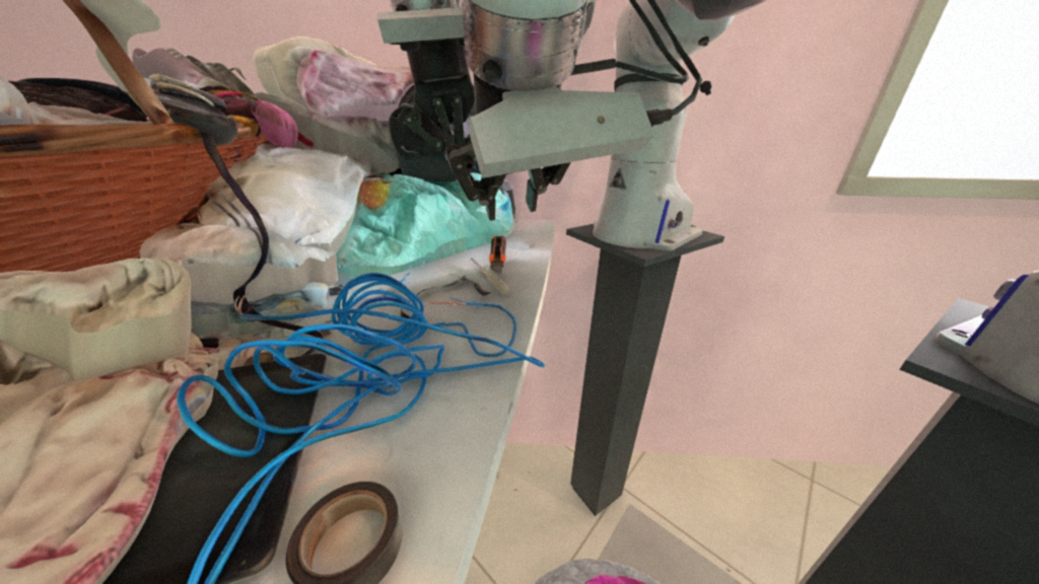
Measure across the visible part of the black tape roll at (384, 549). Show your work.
True size ≈ 5.7 cm
Edges: (293, 532), (402, 532)
Apparent size = 402 - 293 = 109 px
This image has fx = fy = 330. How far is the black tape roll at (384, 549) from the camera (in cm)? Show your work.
Depth = focal length * true size / apparent size = 330 * 5.7 / 109 = 17.3 cm
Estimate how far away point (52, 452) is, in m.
0.195
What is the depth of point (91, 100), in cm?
34.1
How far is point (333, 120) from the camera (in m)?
0.508
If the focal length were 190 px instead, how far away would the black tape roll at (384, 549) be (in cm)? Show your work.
Depth = focal length * true size / apparent size = 190 * 5.7 / 109 = 9.9 cm
